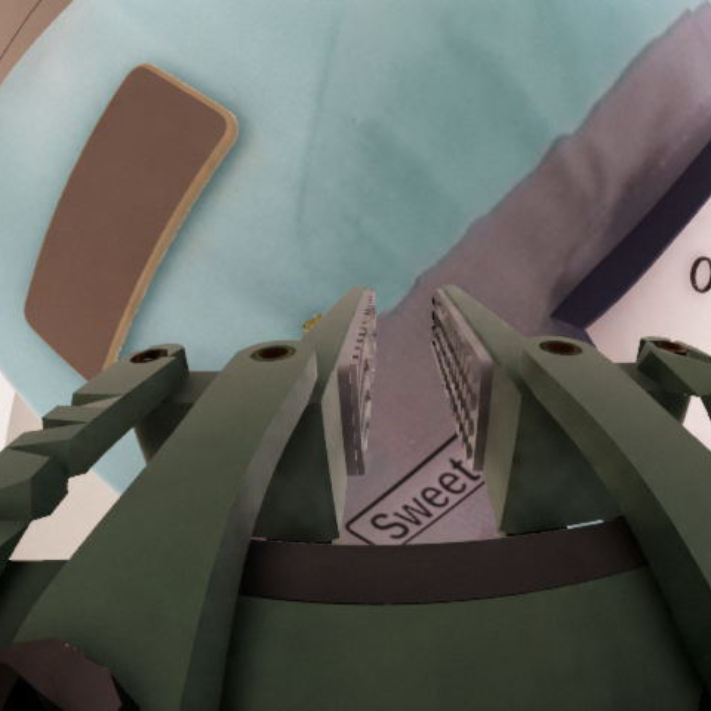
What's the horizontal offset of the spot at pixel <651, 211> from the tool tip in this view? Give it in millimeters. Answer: Probably 133 mm right.
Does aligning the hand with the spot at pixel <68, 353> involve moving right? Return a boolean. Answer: false
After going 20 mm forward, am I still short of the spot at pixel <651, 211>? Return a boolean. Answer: true
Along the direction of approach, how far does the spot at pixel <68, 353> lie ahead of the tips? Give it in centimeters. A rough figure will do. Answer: 3 cm in the pointing direction.
